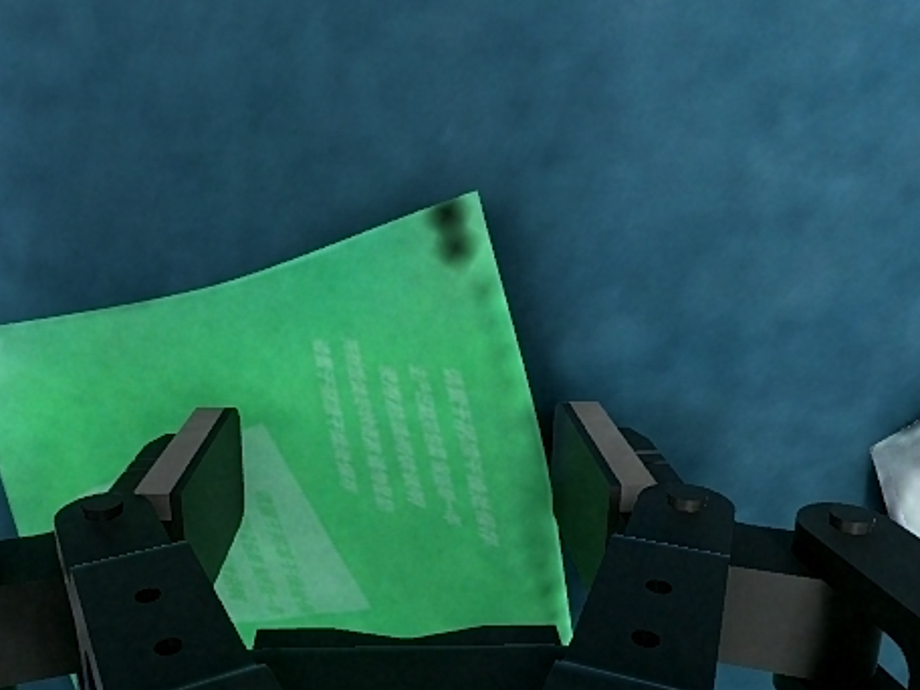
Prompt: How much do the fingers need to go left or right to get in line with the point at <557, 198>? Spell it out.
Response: one inch right

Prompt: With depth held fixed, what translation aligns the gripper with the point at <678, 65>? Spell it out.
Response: two inches right / three inches up

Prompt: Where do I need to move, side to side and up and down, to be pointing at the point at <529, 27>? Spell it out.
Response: one inch right / three inches up

